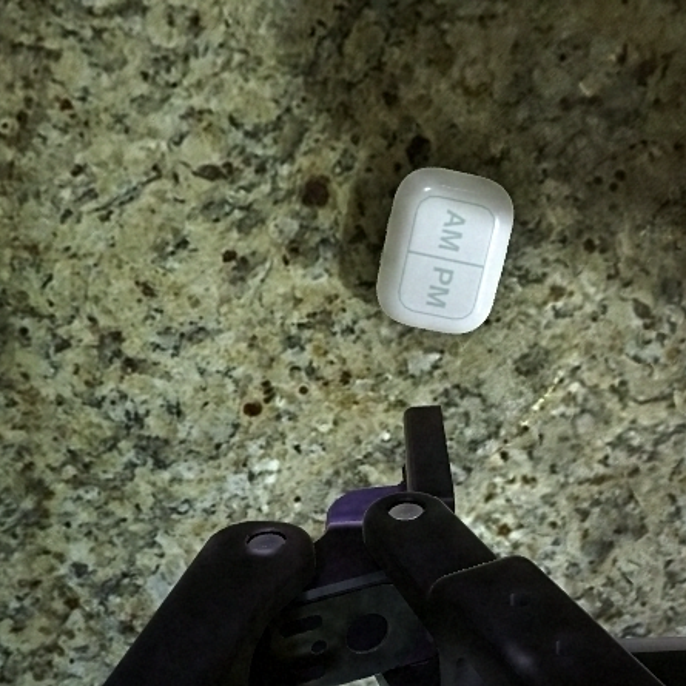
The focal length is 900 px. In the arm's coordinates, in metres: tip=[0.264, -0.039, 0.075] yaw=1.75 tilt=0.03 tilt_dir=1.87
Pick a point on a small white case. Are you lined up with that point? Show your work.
Small white case: pixel (452, 276)
Where the gripper would land: (492, 253)
Offset right in the picture ≈ -0.015 m
Offset up in the picture ≈ -0.009 m
Picture right, in the arm's axes = (cos(yaw), sin(yaw)) = (cos(1.75), sin(1.75)) = (-0.178, 0.984)
Picture up, in the arm's axes = (-sin(yaw), cos(yaw)) = (-0.984, -0.178)
Move = offset right × picture right + offset up × picture up = -0.015 × (-0.178, 0.984) + (-0.009) × (-0.984, -0.178) = (0.012, -0.013) m
Target = tip + move = (0.264, -0.039) + (0.012, -0.013) = (0.276, -0.052) m
Distance to move = √(0.012² + (-0.013)²) = 0.018 m
Lined up (within 0.02 m)? 0.018 < 0.02, so yes
